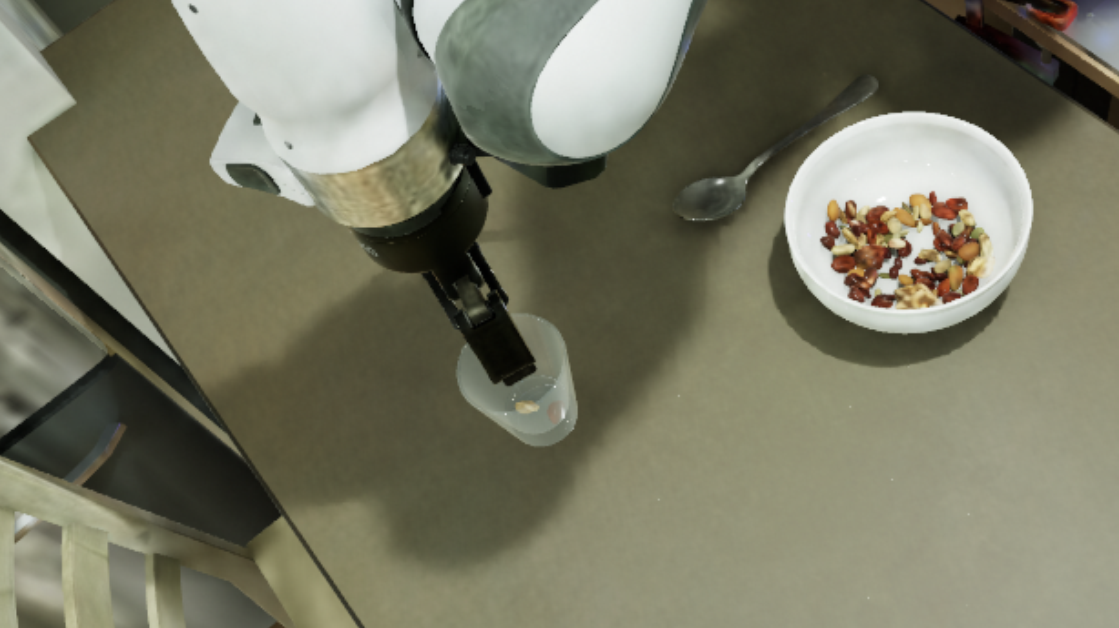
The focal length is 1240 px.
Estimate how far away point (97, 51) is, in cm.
118.9
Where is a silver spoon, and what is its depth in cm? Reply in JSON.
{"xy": [718, 192], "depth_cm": 95.2}
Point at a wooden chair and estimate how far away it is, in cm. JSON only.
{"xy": [268, 559], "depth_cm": 123.8}
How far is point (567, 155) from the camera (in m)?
0.507
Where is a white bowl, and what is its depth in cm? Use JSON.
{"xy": [897, 157], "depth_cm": 89.7}
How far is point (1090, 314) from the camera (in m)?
0.843
